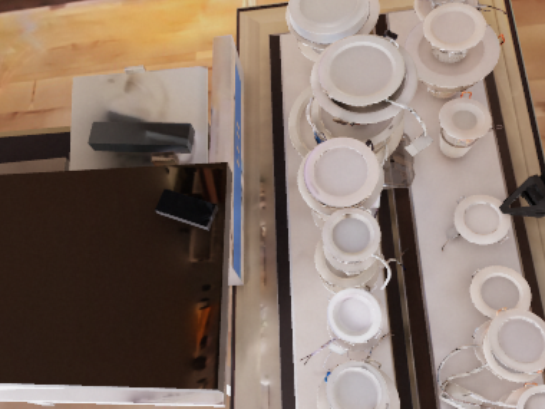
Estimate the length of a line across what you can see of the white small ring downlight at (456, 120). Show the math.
Physical size ≈ 9.3 cm
Opposite edges: (444, 104), (474, 143)
Size in the image = sqrt((474 - 444)^2 + (143 - 104)^2) = 49 px
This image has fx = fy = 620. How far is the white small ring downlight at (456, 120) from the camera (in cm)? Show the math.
Distance = focal length * physical size / size in the image = 620 * 9.3 / 49 = 117.7 cm
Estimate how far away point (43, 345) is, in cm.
99.6
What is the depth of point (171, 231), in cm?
102.7
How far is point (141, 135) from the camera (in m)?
1.131
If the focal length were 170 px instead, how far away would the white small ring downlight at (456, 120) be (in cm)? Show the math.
Distance = focal length * physical size / size in the image = 170 * 9.3 / 49 = 32.3 cm
